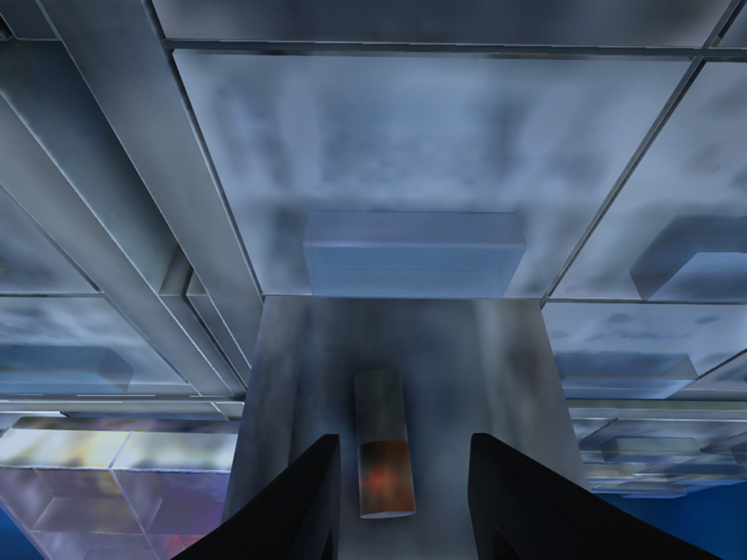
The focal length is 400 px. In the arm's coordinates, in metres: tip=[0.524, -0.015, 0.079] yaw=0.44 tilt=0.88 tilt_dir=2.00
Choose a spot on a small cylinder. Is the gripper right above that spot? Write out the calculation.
Small cylinder: pixel (389, 501)
Spot straight below the gripper: (395, 490)
Offset right in the image ≈ -0.001 m
Offset up in the image ≈ -0.003 m
Image right, in the arm's axes = (cos(yaw), sin(yaw)) = (cos(0.44), sin(0.44)) = (0.905, 0.426)
Image up, in the arm's axes = (-sin(yaw), cos(yaw)) = (-0.426, 0.905)
Move = offset right × image right + offset up × image up = -0.001 × (0.905, 0.426) + (-0.003) × (-0.426, 0.905) = (0.000, -0.003) m
Target = tip + move = (0.524, -0.015) + (0.000, -0.003) = (0.524, -0.018) m
Distance to move = √(0.000² + (-0.003)²) = 0.003 m
Lined up (within 0.02 m)? 0.003 < 0.02, so yes
